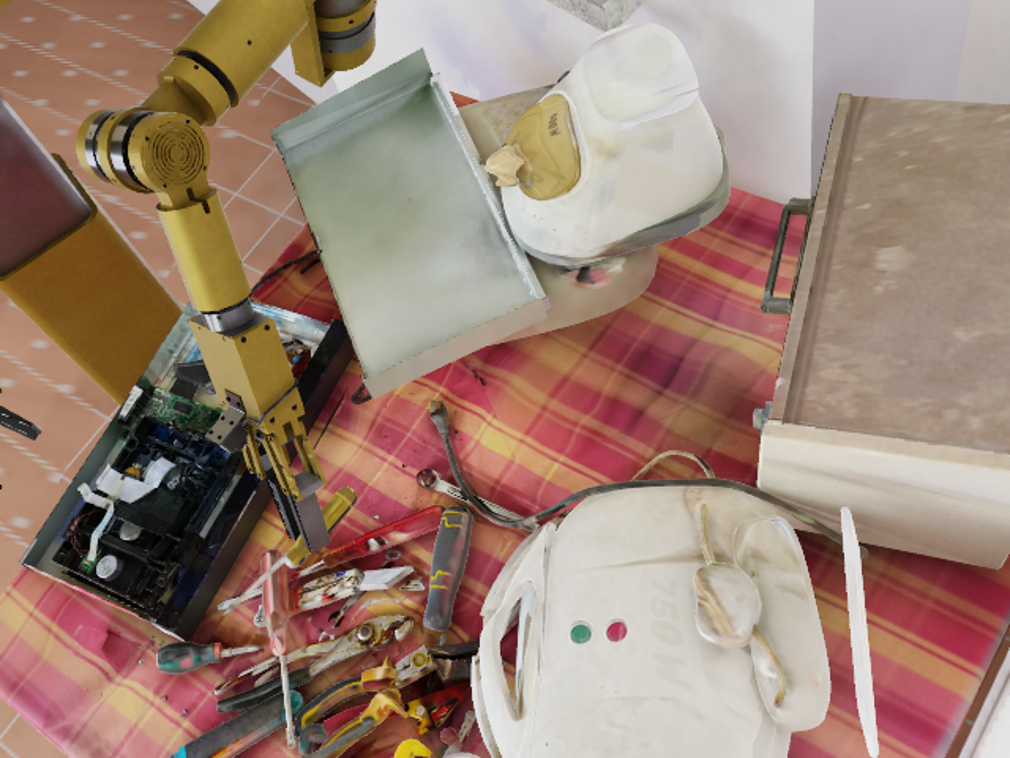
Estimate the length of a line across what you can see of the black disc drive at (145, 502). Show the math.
Real size ≈ 18.9 cm
Endpoints: (101, 592), (182, 429)
Size in the image = sqrt((182 - 101)^2 + (592 - 429)^2) = 182 px
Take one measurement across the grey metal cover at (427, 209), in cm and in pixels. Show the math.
Real size ≈ 20.0 cm
Endpoints: (321, 262), (490, 179)
Size in the image = sqrt((490 - 321)^2 + (262 - 179)^2) = 188 px
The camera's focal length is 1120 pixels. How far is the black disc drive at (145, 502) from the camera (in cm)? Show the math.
Distance from the camera = focal length * real size / size in the image = 1120 * 18.9 / 182 = 116.3 cm
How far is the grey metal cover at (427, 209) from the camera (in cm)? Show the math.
Distance from the camera = focal length * real size / size in the image = 1120 * 20.0 / 188 = 119.1 cm
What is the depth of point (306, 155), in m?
1.271
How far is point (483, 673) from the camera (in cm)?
95.1
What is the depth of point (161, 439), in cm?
122.3
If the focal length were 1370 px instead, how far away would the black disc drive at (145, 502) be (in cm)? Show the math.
Distance from the camera = focal length * real size / size in the image = 1370 * 18.9 / 182 = 142.3 cm
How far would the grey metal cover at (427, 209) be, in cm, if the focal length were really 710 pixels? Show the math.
Distance from the camera = focal length * real size / size in the image = 710 * 20.0 / 188 = 75.5 cm
